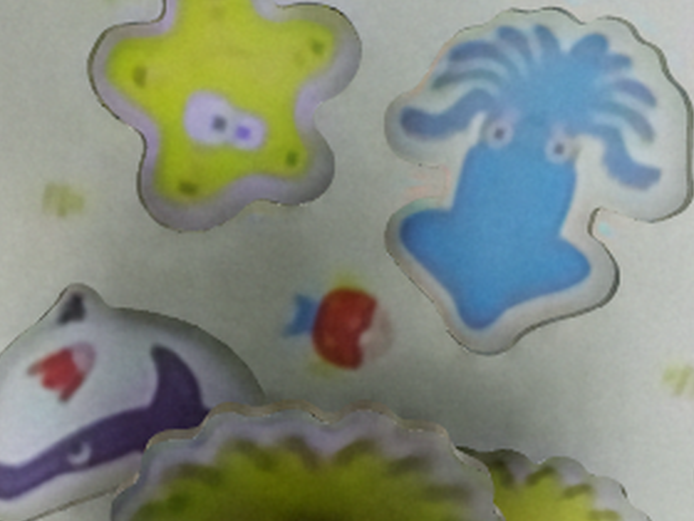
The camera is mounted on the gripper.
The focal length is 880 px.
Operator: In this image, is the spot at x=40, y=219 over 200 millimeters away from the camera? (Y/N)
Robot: N
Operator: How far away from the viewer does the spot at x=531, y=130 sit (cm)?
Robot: It's roughly 16.5 centimeters from the lens.
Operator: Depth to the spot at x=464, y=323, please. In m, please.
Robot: Depth: 0.171 meters.
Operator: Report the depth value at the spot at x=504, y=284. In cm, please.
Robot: 17.0 centimeters or so.
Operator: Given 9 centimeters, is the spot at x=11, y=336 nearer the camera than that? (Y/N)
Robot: N
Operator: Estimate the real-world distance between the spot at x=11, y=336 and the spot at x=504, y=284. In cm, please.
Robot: roughly 9.5 centimeters
